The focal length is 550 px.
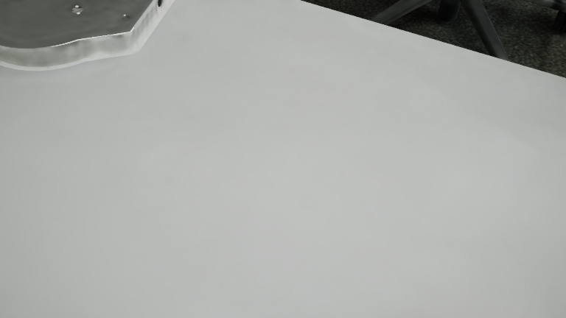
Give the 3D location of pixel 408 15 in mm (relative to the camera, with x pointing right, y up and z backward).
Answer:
(369, 423, -1617)

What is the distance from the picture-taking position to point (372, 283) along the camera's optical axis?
35.3 centimetres

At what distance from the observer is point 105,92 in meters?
0.465

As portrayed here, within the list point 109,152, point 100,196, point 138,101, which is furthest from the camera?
point 138,101

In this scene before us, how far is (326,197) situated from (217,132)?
10.5 centimetres

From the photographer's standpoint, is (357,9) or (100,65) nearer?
(100,65)

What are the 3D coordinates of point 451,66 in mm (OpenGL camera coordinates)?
(151, 83, -492)

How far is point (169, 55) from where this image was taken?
1.632 ft

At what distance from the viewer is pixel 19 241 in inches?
14.55

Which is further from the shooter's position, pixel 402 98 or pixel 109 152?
pixel 402 98

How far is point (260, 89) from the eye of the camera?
470 mm

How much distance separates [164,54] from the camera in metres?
0.499

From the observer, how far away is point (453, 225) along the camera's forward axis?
38.2cm

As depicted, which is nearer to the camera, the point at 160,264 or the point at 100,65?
the point at 160,264

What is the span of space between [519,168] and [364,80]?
14.6 centimetres

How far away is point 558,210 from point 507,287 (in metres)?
0.080

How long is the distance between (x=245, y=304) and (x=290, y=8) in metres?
0.317

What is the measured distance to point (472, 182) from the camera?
1.336 ft

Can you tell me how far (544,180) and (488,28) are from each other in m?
1.070

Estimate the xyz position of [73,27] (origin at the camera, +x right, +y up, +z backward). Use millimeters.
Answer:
(-186, 117, -489)

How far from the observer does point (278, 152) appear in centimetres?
42.4

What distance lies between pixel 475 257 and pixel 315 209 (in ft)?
0.366

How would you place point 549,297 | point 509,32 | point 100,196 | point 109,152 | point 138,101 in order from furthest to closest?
point 509,32 → point 138,101 → point 109,152 → point 100,196 → point 549,297
